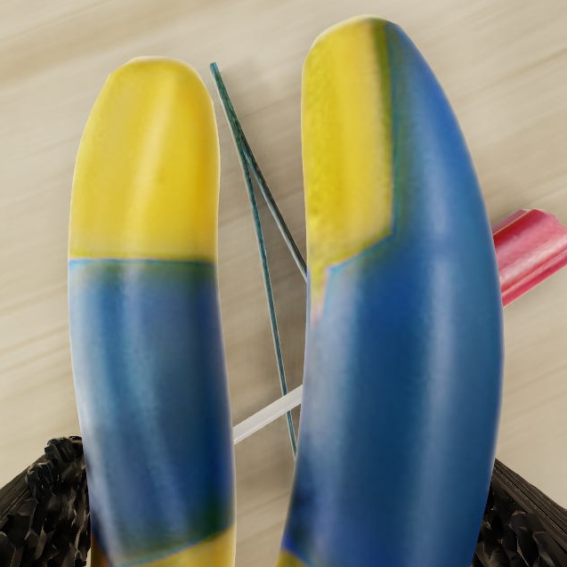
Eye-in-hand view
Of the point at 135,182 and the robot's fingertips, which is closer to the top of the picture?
the point at 135,182

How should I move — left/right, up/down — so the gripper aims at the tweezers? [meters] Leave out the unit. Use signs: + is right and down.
-0.005, -0.045

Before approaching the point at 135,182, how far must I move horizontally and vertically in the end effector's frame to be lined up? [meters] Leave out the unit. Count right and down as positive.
-0.021, -0.048

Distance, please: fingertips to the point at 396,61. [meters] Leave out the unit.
0.069

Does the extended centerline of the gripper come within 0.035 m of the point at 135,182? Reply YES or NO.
NO

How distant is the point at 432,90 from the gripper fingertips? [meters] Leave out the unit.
0.067

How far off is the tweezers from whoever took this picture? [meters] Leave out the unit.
0.118

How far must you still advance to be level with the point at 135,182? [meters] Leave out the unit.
0.011

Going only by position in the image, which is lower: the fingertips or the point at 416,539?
the point at 416,539

